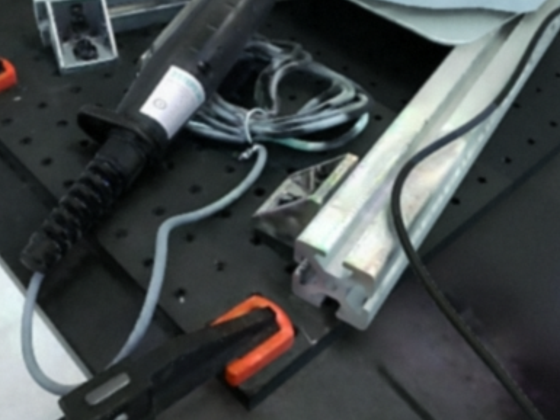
Pixel (16, 191) is at a depth of 413 mm.
Along the camera's viewing axis, pixel (457, 210) is 400 mm out.
Of the two, pixel (188, 336) and pixel (345, 148), the farther is pixel (345, 148).
Seen from the camera, pixel (32, 361) lies at a depth of 325 mm.
The estimated distance from pixel (345, 148) to pixel (32, 361) is 211 mm.
